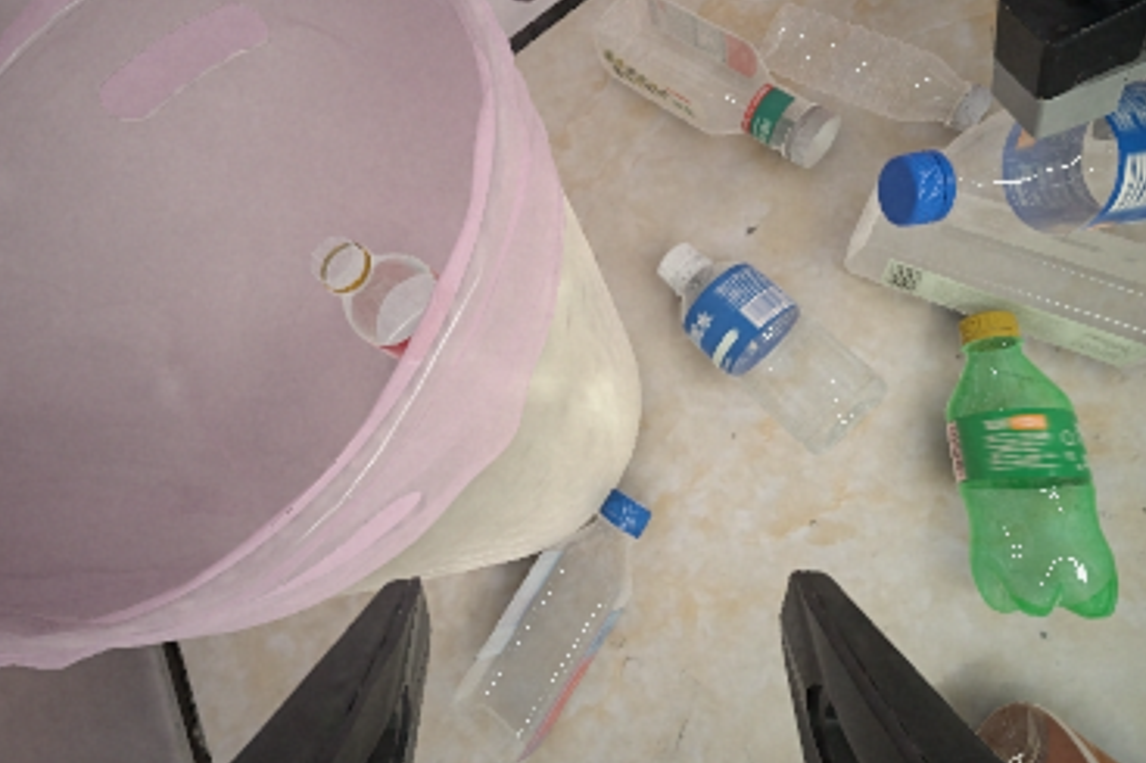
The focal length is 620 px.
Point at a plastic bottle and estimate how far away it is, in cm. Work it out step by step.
Location: (534, 627)
Opposite edges: (507, 609), (591, 661)
Size in the image = √((591 − 507)² + (661 − 609)²) = 99 px
Actual size ≈ 5.6 cm
Distance = focal length × actual size / size in the image = 620 × 5.6 / 99 = 35.1 cm
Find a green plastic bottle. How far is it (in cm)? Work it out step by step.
Location: (998, 428)
Opposite edges: (984, 330), (1054, 609)
Size in the image = √((1054 − 984)² + (609 − 330)²) = 288 px
Actual size ≈ 14.4 cm
Distance = focal length × actual size / size in the image = 620 × 14.4 / 288 = 31.0 cm
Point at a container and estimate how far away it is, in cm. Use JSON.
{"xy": [179, 446], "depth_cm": 31.0}
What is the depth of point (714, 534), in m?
0.395
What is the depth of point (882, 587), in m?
0.360
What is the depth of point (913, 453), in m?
0.379
